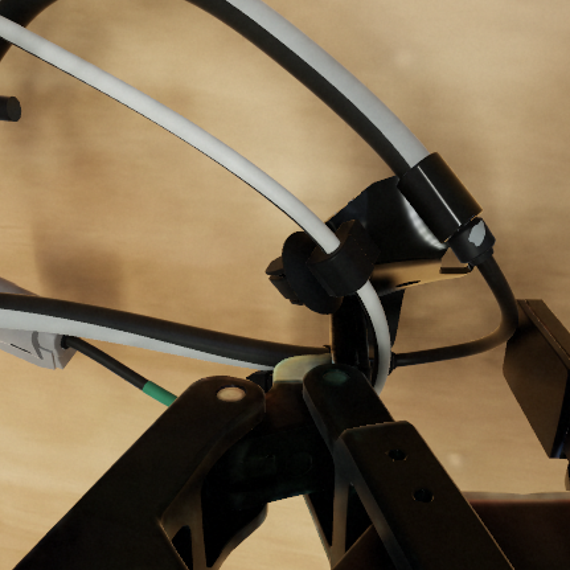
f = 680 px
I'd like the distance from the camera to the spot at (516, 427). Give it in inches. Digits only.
8.4

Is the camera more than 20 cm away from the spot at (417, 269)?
no

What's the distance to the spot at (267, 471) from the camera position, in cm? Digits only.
11.9

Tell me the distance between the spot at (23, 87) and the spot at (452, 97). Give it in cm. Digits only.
13.1

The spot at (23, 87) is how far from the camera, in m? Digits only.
0.224

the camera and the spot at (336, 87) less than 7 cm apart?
no

